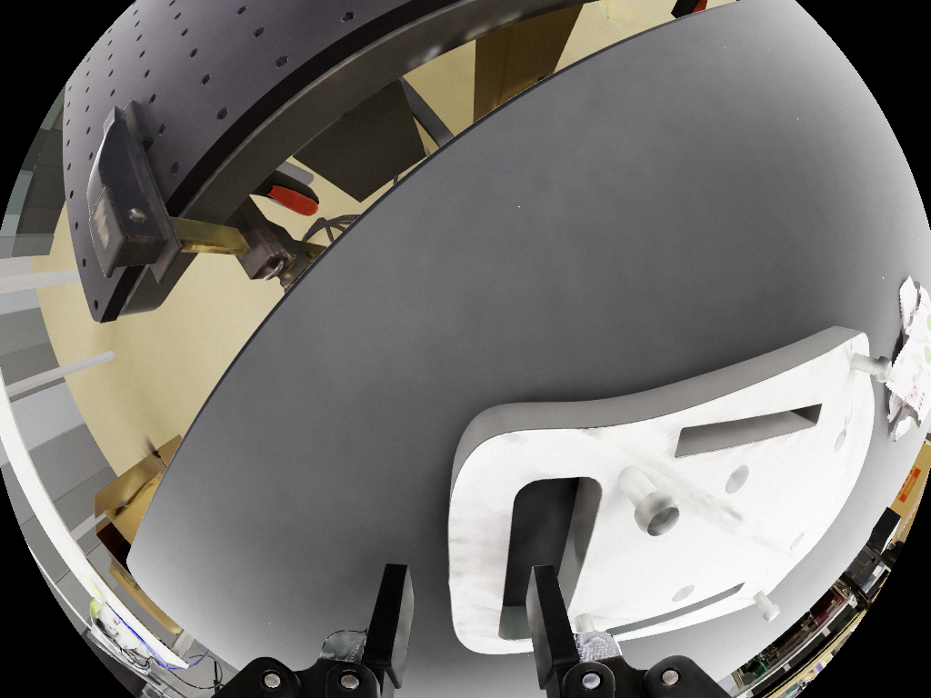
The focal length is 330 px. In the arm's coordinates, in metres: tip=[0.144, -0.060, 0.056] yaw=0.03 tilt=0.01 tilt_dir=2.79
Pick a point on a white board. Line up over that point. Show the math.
White board: pixel (730, 485)
Spot straight below the gripper: (470, 567)
Offset right in the picture ≈ 0.103 m
Offset up in the picture ≈ 0.021 m
Picture right, in the arm's axes = (cos(yaw), sin(yaw)) = (cos(0.03), sin(0.03)) = (1.000, 0.030)
Picture up, in the arm's axes = (-sin(yaw), cos(yaw)) = (-0.030, 1.000)
Move = offset right · picture right + offset up · picture up = 0.103 · (1.000, 0.030) + 0.021 · (-0.030, 1.000) = (0.102, 0.024) m
Goal = tip + move = (0.144, -0.060) + (0.102, 0.024) = (0.246, -0.036) m
Distance to move = √(0.102² + 0.024²) = 0.105 m
Already lined up (within 0.02 m)? 0.105 ≥ 0.02, so no
